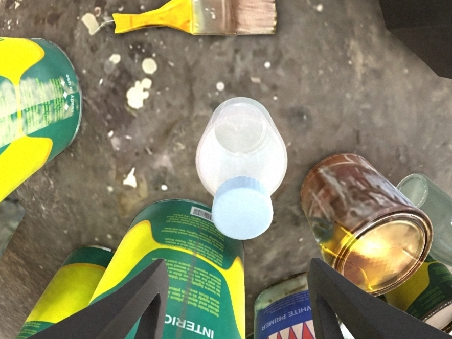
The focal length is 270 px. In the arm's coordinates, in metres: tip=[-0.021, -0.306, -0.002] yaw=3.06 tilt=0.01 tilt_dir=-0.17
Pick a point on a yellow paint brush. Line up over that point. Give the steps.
Yellow paint brush: pixel (251, 12)
Spot straight below the gripper: (238, 229)
Gap right in the picture ≈ 0.011 m
Gap up in the picture ≈ 0.130 m
Picture right, in the arm's axes = (cos(yaw), sin(yaw)) = (cos(3.06), sin(3.06)) = (-0.997, 0.082)
Picture up, in the arm's axes = (-sin(yaw), cos(yaw)) = (-0.082, -0.997)
Move = gap right × picture right + gap up × picture up = 0.011 × (-0.997, 0.082) + 0.130 × (-0.082, -0.997) = (-0.022, -0.129) m
Target = tip + move = (-0.021, -0.306) + (-0.022, -0.129) = (-0.043, -0.435) m
Distance to move = √((-0.022)² + (-0.129)²) = 0.131 m
Lined up before moving (within 0.02 m)? 0.131 ≥ 0.02, so no
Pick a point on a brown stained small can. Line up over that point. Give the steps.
Brown stained small can: pixel (360, 225)
Spot straight below the gripper: (238, 229)
Gap right in the picture ≈ 0.094 m
Gap up in the picture ≈ -0.033 m
Picture right, in the arm's axes = (cos(yaw), sin(yaw)) = (cos(3.06), sin(3.06)) = (-0.997, 0.082)
Picture up, in the arm's axes = (-sin(yaw), cos(yaw)) = (-0.082, -0.997)
Move = gap right × picture right + gap up × picture up = 0.094 × (-0.997, 0.082) + (-0.033) × (-0.082, -0.997) = (-0.091, 0.041) m
Target = tip + move = (-0.021, -0.306) + (-0.091, 0.041) = (-0.112, -0.265) m
Distance to move = √((-0.091)² + 0.041²) = 0.100 m
Lined up before moving (within 0.02 m)? 0.100 ≥ 0.02, so no
